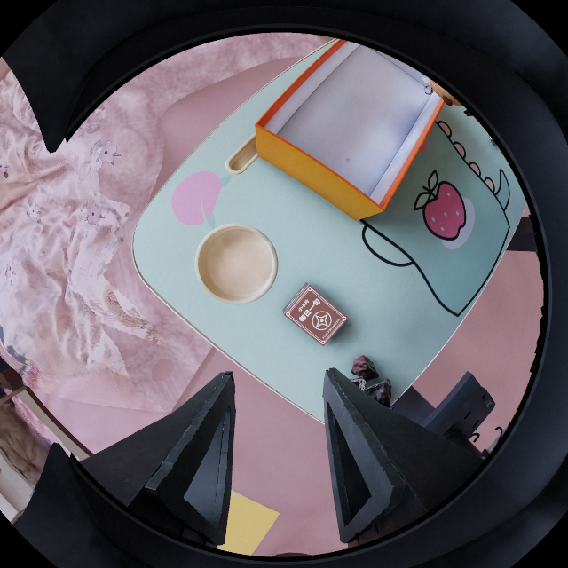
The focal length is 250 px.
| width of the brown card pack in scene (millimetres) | 39 |
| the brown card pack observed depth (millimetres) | 245 |
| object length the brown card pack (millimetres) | 57 |
